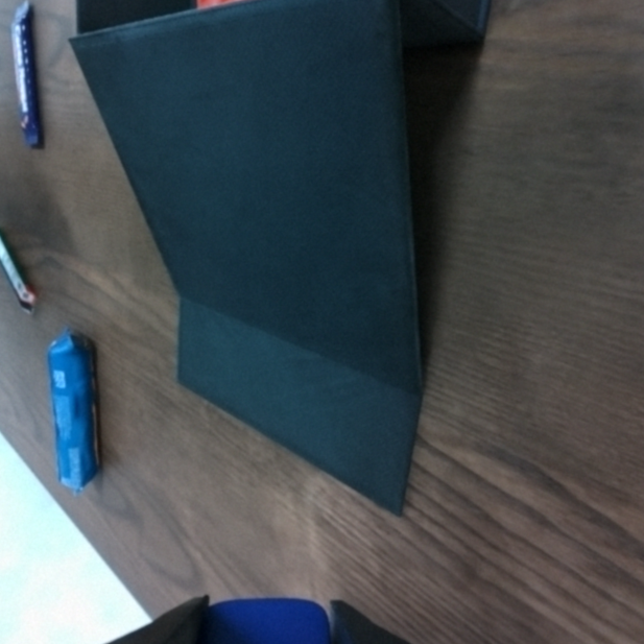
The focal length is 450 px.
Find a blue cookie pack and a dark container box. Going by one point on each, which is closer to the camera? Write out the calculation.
Blue cookie pack: at (75, 442), depth ≈ 45.1 cm
Dark container box: at (231, 192), depth ≈ 23.1 cm
Comparison: 23.1 < 45.1
Answer: dark container box
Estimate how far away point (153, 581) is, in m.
0.441
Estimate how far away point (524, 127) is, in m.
0.181
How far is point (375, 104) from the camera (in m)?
0.152
